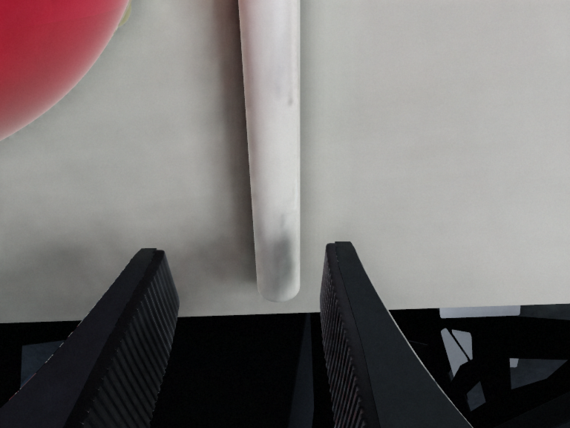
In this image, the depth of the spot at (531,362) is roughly 44.2 inches.
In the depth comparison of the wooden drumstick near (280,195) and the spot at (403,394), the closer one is the spot at (403,394).
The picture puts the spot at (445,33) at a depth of 4.0 inches.
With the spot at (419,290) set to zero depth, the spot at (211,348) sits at 7.1 inches.
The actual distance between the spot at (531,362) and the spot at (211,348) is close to 44.2 inches.
